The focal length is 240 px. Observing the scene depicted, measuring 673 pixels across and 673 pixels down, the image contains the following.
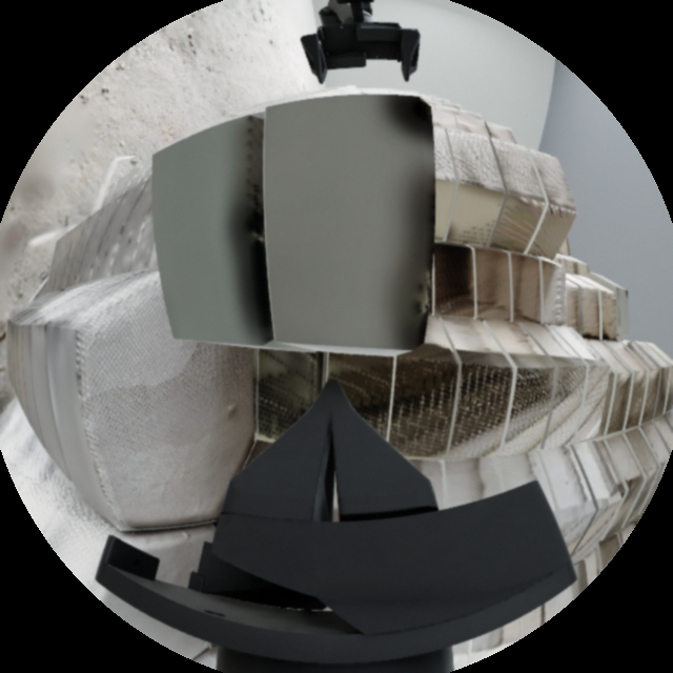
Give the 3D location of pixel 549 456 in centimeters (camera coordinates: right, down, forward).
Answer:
(27.9, 15.8, 20.6)

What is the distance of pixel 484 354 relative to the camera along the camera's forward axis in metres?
0.252

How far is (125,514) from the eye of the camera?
0.243 ft

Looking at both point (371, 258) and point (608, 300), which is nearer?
point (371, 258)

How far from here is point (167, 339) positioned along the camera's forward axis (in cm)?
12.9

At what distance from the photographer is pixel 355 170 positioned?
0.263ft

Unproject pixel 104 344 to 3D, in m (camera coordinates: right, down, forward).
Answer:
(-0.114, 0.004, 0.082)

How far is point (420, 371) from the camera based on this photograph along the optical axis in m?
0.249

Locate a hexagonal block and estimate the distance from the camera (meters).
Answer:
(352, 219), 0.089 meters

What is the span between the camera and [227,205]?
9.2cm

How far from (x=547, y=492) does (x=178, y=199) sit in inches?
16.55

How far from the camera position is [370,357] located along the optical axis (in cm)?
25.9

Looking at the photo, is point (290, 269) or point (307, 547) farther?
point (290, 269)

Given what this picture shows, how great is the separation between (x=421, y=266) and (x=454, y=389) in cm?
19.9

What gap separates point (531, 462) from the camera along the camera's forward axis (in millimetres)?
209

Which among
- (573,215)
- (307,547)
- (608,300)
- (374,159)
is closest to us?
(307,547)

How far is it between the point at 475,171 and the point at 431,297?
0.663 feet

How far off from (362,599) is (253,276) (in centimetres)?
11.6
